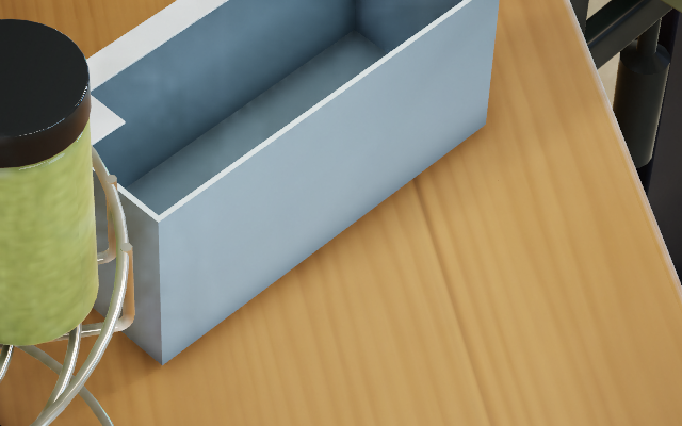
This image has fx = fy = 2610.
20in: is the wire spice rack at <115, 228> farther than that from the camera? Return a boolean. true
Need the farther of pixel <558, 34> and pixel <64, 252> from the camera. pixel <558, 34>
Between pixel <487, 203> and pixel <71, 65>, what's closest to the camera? pixel <71, 65>
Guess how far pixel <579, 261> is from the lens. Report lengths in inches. about 37.2in
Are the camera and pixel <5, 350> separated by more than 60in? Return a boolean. false
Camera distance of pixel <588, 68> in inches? about 39.8in
